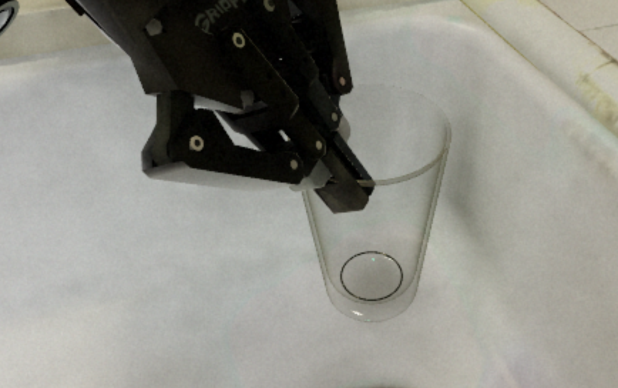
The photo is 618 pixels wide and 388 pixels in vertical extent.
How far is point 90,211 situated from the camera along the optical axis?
39.1 centimetres

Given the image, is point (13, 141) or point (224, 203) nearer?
point (13, 141)

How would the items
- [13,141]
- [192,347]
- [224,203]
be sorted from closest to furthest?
1. [13,141]
2. [192,347]
3. [224,203]

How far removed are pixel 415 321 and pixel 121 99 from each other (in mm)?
235

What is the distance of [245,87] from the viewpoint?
23.0 cm

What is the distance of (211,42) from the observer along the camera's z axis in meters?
0.22

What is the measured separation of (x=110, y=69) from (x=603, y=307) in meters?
0.30

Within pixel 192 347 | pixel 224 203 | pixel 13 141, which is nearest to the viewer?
pixel 13 141

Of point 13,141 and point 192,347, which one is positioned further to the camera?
point 192,347

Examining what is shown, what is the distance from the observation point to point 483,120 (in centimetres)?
37.1

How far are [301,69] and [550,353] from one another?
0.23 m

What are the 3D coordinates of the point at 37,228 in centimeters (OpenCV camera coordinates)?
(-17.3, 2.3, 38.8)

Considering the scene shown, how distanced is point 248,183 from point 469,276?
22.6cm

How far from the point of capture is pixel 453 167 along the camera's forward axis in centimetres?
40.9

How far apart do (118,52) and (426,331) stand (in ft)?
0.86

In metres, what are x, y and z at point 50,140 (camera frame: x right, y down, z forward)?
(-0.153, -0.032, 0.360)

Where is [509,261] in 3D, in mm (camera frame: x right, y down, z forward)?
(131, 44, 363)

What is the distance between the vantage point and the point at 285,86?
0.23 meters

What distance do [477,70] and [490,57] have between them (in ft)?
0.05

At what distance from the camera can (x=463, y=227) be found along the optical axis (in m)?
0.41

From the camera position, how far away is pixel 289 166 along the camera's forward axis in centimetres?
23.7

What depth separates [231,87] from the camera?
0.739 ft

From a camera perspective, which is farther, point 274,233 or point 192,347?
point 274,233
